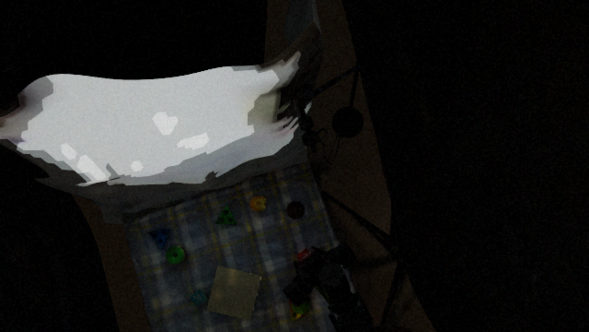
Is the cream square slab more than 0.05 m in width?
A: Yes B: No

A

Find the real distance, not the image one, between the cream square slab located at (240,300) and the blue triangle located at (164,236).
A: 0.49 m B: 0.26 m

B

Tell me the distance from the viewpoint to the blue triangle located at (164,236).
A: 3.09 m B: 1.72 m

B

distance camera the cream square slab
A: 12.32 m B: 6.29 m C: 3.21 m D: 1.64 m

D

